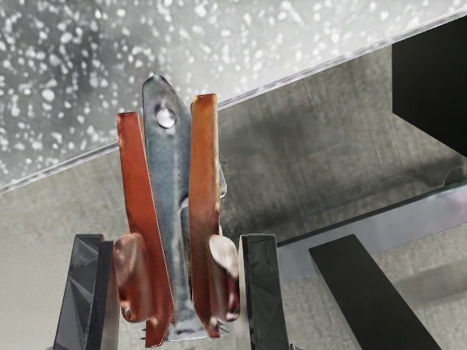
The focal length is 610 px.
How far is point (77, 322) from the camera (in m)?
0.101
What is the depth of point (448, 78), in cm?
73.5
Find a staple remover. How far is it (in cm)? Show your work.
Pixel: (182, 163)
Edge pixels: (159, 75), (182, 340)
Span in pixels = √((182 - 159)² + (340 - 75)²) = 266 px
Real span ≈ 5.7 cm
Depth = focal length × real span / span in pixels = 610 × 5.7 / 266 = 13.1 cm
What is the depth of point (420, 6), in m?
0.160
